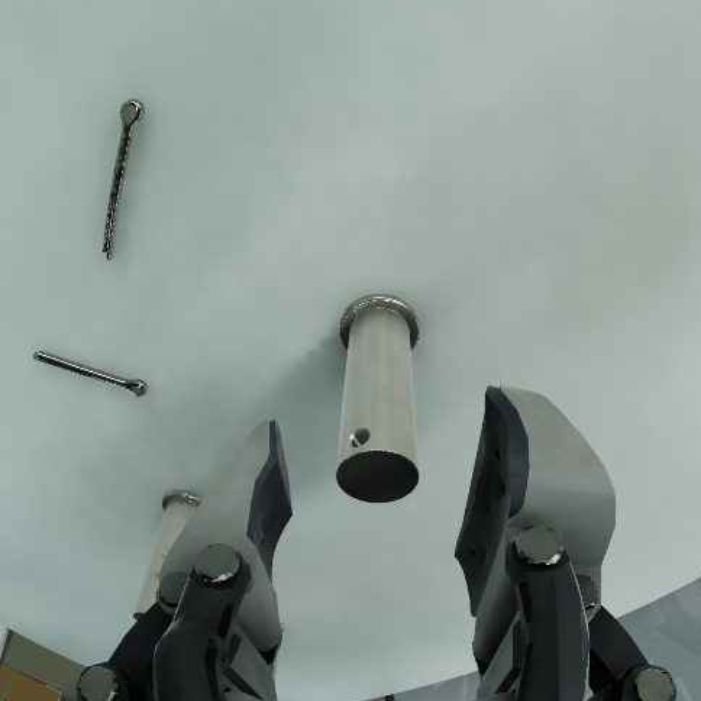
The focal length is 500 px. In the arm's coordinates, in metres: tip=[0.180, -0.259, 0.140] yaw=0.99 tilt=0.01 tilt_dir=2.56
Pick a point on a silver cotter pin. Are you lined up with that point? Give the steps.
Silver cotter pin: pixel (125, 139)
Going straight down, the gripper lands at: (377, 330)
Offset right in the image ≈ -0.072 m
Offset up in the image ≈ 0.072 m
Image right, in the arm's axes = (cos(yaw), sin(yaw)) = (cos(0.99), sin(0.99)) = (0.549, 0.836)
Image up, in the arm's axes = (-sin(yaw), cos(yaw)) = (-0.836, 0.549)
Move = offset right × image right + offset up × image up = -0.072 × (0.549, 0.836) + 0.072 × (-0.836, 0.549) = (-0.100, -0.021) m
Goal = tip + move = (0.180, -0.259) + (-0.100, -0.021) = (0.080, -0.280) m
Distance to move = √((-0.100)² + (-0.021)²) = 0.102 m
Lined up (within 0.02 m)? 0.102 ≥ 0.02, so no
